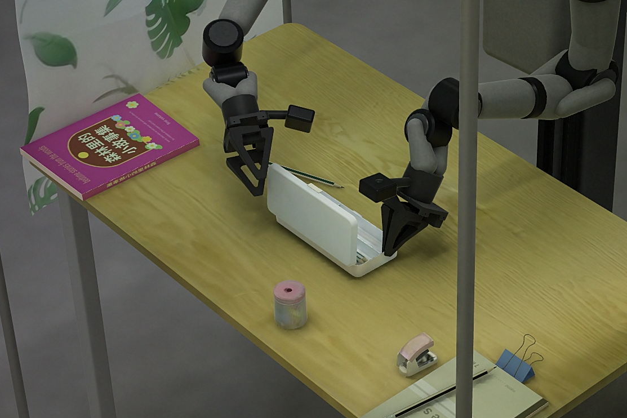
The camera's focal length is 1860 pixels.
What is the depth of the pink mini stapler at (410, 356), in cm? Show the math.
True size: about 6.0 cm
Endpoints: (396, 364), (433, 345)
Size in pixels = sqrt((433 - 396)^2 + (364 - 345)^2) = 42 px
Depth = focal length * true size / size in pixels = 1860 * 6.0 / 42 = 265.7 cm
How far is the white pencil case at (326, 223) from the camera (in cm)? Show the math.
True size: about 22.3 cm
Endpoints: (267, 181), (383, 264)
Size in pixels = sqrt((383 - 267)^2 + (264 - 181)^2) = 143 px
Depth = focal length * true size / size in pixels = 1860 * 22.3 / 143 = 290.1 cm
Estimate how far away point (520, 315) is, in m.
2.732
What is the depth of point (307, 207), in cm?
282.6
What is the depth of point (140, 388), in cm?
374.7
